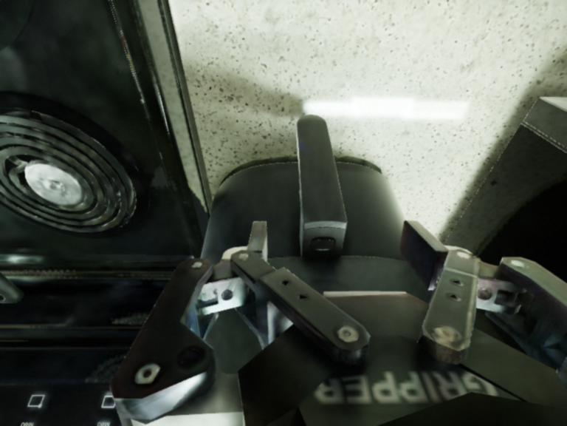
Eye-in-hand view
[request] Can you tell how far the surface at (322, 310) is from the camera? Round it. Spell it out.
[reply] three inches
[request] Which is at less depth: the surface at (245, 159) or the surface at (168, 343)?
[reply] the surface at (168, 343)
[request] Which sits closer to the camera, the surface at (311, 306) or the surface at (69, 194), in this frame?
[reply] the surface at (311, 306)
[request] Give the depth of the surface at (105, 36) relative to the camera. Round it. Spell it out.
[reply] eight inches
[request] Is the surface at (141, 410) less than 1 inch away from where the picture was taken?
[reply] no
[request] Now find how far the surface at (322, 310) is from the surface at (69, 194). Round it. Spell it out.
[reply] thirteen inches
